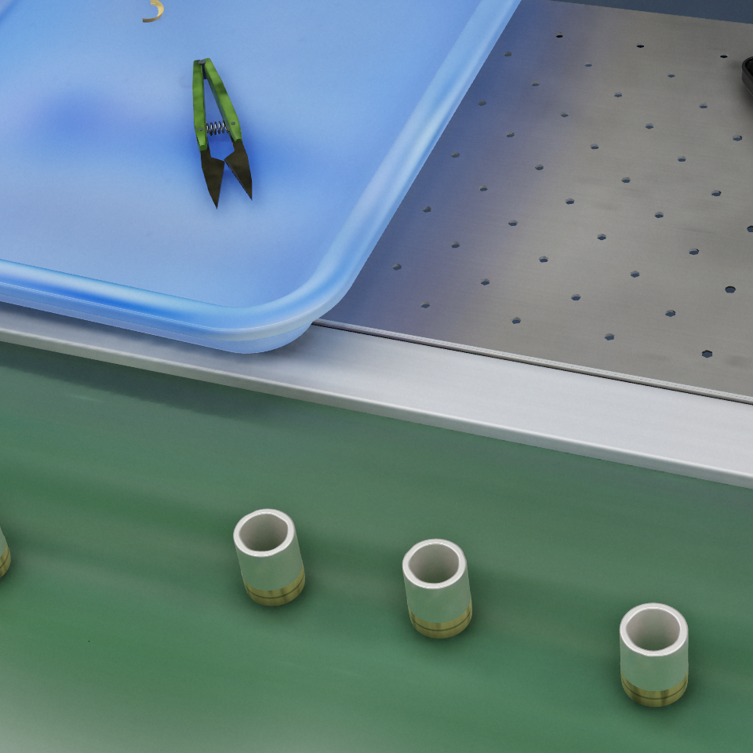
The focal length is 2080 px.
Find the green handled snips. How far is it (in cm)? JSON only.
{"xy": [203, 67], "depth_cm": 101.1}
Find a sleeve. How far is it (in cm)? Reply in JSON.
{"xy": [439, 596], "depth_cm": 74.7}
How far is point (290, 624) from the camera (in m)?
0.781
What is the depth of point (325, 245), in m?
0.915
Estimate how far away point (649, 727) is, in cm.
72.7
